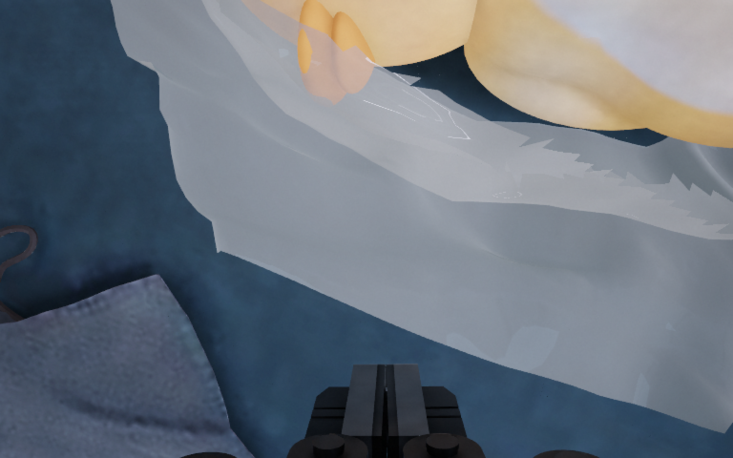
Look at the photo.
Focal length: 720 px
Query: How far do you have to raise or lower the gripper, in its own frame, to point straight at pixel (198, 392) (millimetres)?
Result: 45 mm down.
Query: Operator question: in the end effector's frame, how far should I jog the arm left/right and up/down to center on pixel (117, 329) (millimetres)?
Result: 101 mm left and 19 mm down.
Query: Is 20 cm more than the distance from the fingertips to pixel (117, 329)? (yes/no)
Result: Yes.
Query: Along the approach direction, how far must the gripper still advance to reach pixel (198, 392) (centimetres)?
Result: Around 12 cm.
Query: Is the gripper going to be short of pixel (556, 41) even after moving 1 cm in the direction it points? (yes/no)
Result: Yes.
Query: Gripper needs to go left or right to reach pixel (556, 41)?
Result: Right.
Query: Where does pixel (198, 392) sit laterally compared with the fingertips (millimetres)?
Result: 72 mm left.
